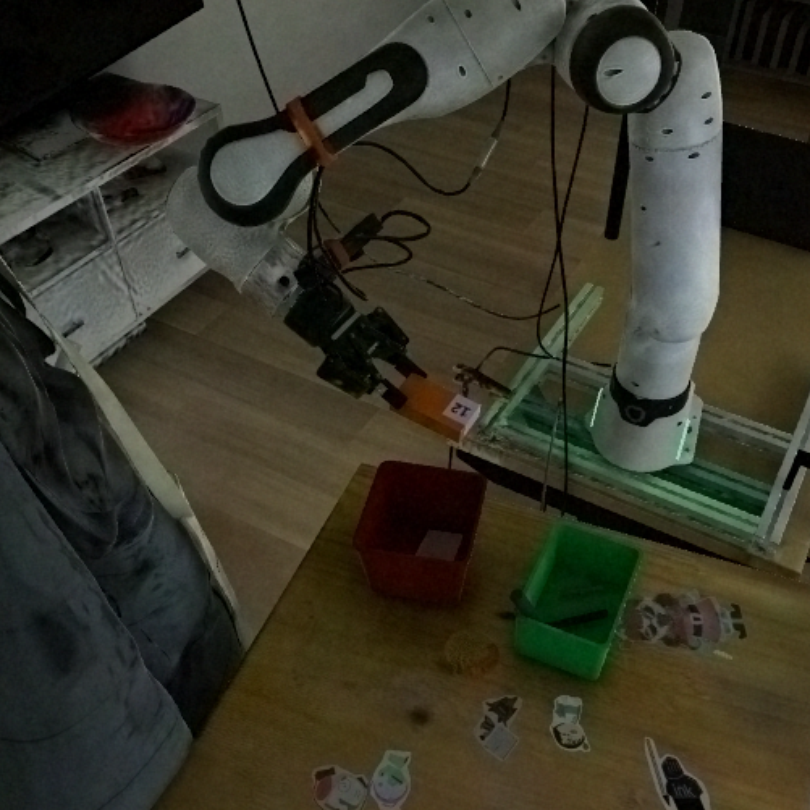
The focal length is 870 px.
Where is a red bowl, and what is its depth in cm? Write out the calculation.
Pixel: (135, 113)
Endpoints: (72, 121), (195, 109)
Size in the image = sqrt((195 - 72)**2 + (121 - 109)**2) = 124 px
Real size ~ 33.1 cm
Depth = focal length * real size / size in the image = 870 * 33.1 / 124 = 232.2 cm
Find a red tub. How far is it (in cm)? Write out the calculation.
Pixel: (416, 497)
Endpoints: (401, 596), (430, 465)
Size in the image = sqrt((430 - 401)**2 + (596 - 465)**2) = 134 px
Real size ~ 15.4 cm
Depth = focal length * real size / size in the image = 870 * 15.4 / 134 = 100.0 cm
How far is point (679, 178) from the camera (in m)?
1.02
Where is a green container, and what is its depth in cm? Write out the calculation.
Pixel: (574, 556)
Endpoints: (548, 664), (597, 533)
Size in the image = sqrt((597 - 548)**2 + (664 - 533)**2) = 140 px
Real size ~ 15.5 cm
Depth = focal length * real size / size in the image = 870 * 15.5 / 140 = 96.3 cm
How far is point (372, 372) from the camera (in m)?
1.00
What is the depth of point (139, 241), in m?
2.53
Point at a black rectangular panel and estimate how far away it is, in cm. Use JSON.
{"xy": [765, 165], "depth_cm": 177.8}
